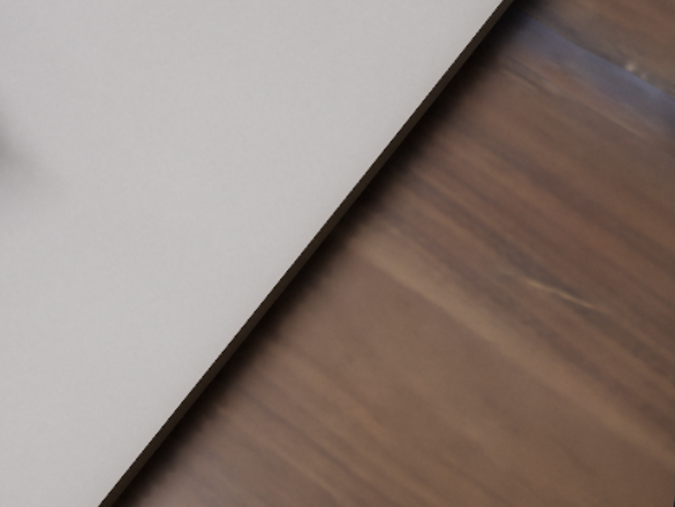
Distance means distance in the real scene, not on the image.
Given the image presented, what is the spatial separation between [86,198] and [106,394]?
0.054 meters

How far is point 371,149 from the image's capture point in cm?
24.6

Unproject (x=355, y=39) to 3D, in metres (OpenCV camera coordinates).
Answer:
(0.005, -0.060, 0.256)

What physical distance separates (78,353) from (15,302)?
0.022m

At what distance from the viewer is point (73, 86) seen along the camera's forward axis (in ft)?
0.826

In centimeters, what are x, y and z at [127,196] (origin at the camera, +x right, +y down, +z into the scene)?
(-5.7, -1.5, 24.2)

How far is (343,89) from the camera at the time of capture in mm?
252

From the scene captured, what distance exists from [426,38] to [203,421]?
0.123 m

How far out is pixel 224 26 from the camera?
0.258 m

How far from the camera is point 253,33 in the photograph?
25.7 cm

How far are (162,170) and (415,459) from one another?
0.338 feet

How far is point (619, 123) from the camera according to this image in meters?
0.267

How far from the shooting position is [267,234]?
23.9 centimetres

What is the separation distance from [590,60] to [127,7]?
0.452 ft

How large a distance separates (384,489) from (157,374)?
66mm

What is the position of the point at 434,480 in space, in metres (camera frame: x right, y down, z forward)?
(0.026, 0.060, 0.233)

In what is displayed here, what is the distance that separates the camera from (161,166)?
0.244 metres

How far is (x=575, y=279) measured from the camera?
25.1 cm
